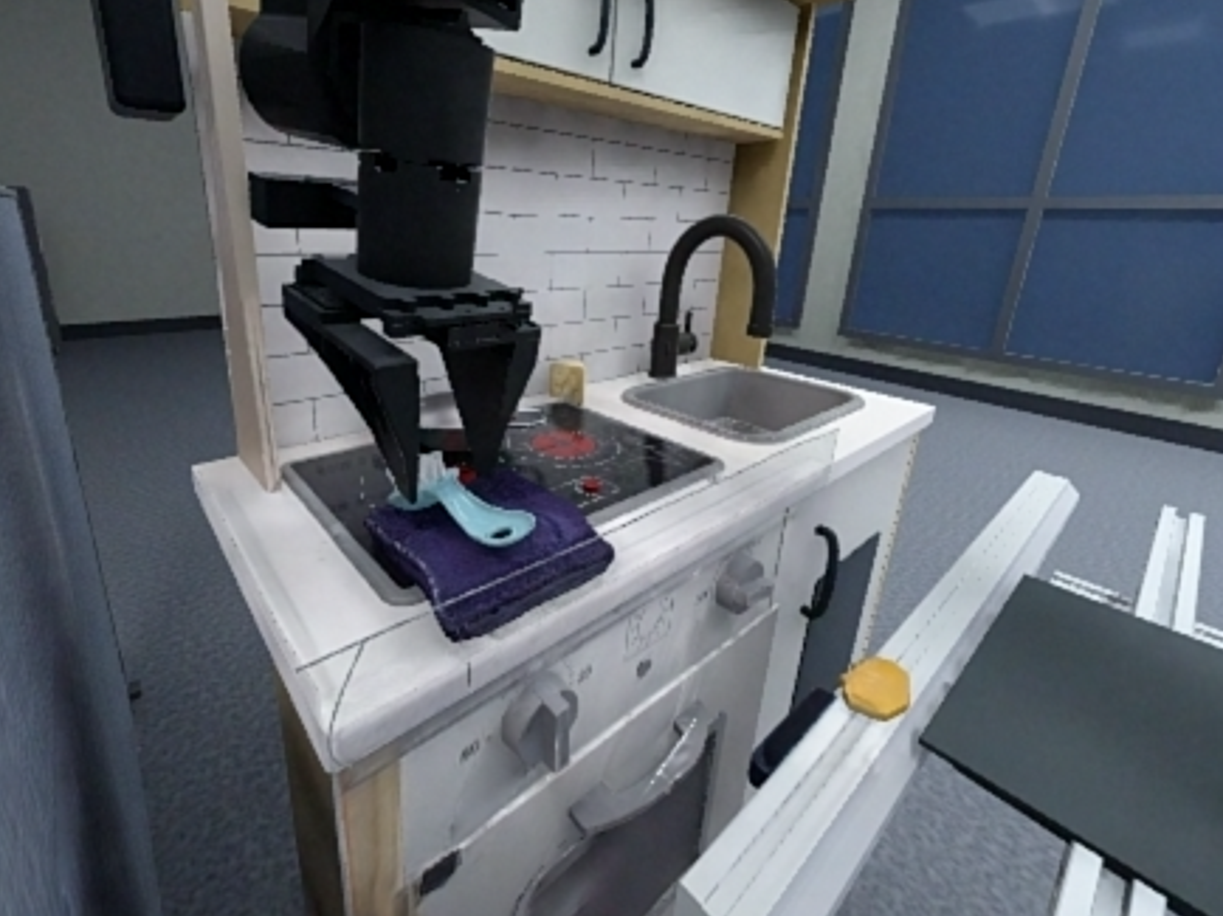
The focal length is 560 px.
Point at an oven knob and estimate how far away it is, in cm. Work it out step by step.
Position in the image: (550, 720)
Edges: (504, 712), (571, 725)
Size in pixels = sqrt((571 - 504)^2 + (725 - 712)^2) = 68 px
True size: about 3.2 cm
Distance from the camera = focal length * true size / size in pixels = 560 * 3.2 / 68 = 26.4 cm
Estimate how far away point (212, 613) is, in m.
1.184
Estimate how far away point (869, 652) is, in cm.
114.1
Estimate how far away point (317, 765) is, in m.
0.405
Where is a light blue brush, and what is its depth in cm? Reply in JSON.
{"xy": [469, 511], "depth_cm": 29.8}
